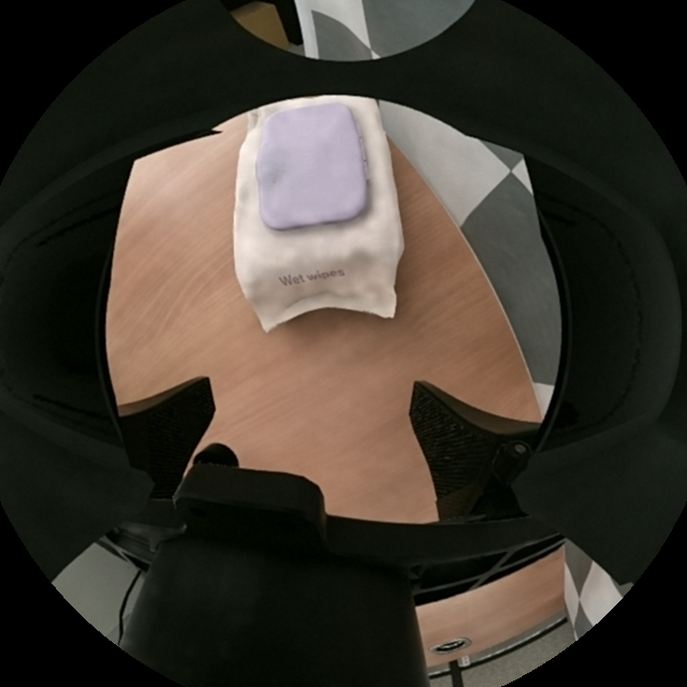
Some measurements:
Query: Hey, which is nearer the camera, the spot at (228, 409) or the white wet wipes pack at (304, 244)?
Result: white wet wipes pack at (304, 244)
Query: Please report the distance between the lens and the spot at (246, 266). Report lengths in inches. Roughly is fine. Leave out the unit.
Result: 6
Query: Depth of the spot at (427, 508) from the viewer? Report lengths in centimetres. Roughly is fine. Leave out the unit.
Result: 21
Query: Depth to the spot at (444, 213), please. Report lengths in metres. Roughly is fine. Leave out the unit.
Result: 0.20
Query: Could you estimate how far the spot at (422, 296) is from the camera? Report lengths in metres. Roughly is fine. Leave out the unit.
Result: 0.20
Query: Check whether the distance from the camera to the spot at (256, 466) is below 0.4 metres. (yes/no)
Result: Yes
